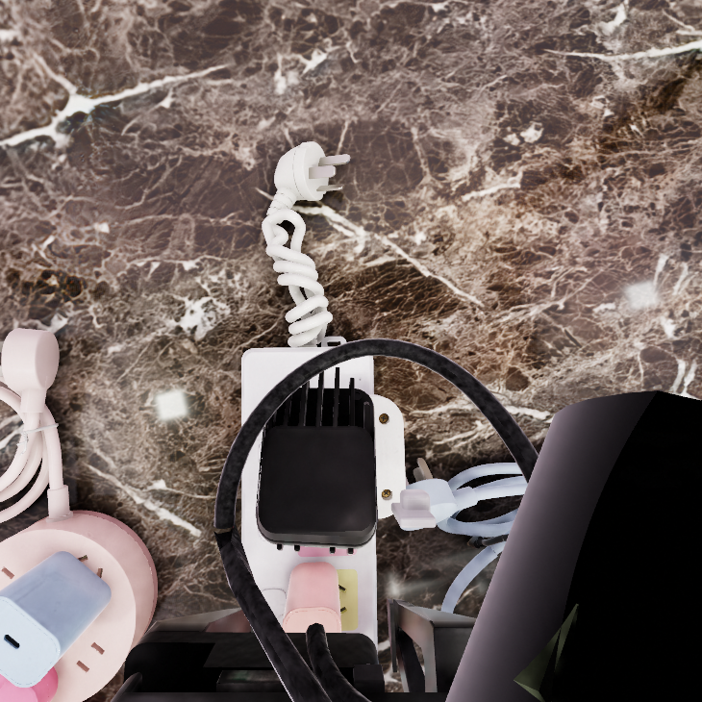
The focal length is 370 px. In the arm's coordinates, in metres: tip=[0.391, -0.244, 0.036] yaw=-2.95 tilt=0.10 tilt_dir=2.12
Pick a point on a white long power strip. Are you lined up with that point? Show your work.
White long power strip: at (303, 182)
Where the gripper would land: (323, 579)
Gap right in the image ≈ -0.013 m
Gap up in the image ≈ 0.233 m
Image right, in the arm's axes = (cos(yaw), sin(yaw)) = (cos(-2.95), sin(-2.95)) = (-0.982, -0.190)
Image up, in the arm's axes = (-sin(yaw), cos(yaw)) = (0.190, -0.982)
Move = gap right × image right + gap up × image up = -0.013 × (-0.982, -0.190) + 0.233 × (0.190, -0.982) = (0.057, -0.226) m
Goal = tip + move = (0.391, -0.244) + (0.057, -0.226) = (0.448, -0.470) m
Distance to move = √(0.057² + (-0.226)²) = 0.233 m
Lined up (within 0.02 m)? 0.233 ≥ 0.02, so no
